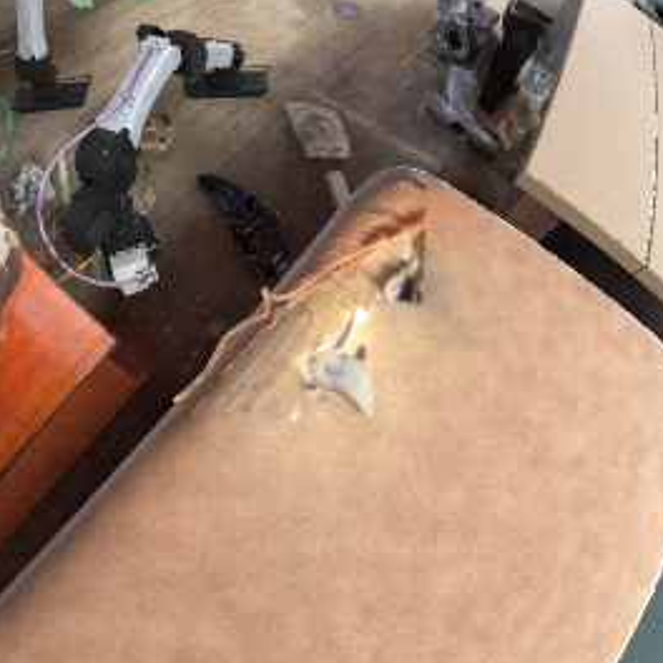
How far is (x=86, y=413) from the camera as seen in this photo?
0.593 m

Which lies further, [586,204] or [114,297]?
[114,297]

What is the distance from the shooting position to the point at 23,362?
499mm

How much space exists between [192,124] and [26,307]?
2.008 ft

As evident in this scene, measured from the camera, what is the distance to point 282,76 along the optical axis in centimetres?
101.4

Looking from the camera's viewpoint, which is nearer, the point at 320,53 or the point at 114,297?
the point at 114,297

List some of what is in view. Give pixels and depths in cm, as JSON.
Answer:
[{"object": "orange box", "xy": [23, 438], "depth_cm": 47.3}]

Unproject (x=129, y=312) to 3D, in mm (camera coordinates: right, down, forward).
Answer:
(-367, -24, 769)

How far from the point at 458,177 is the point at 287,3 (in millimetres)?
782

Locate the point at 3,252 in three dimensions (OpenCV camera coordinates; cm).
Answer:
(-41.4, -8.1, 46.1)

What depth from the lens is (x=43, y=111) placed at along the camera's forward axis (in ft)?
2.795

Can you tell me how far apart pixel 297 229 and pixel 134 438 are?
1.660 ft

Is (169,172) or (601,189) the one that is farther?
(169,172)

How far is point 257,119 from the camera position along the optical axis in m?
0.955

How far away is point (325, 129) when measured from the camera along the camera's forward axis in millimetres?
909

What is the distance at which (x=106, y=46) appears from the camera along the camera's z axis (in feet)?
3.114

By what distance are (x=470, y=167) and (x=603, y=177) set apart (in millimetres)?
659

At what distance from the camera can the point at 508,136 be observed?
102.4 cm
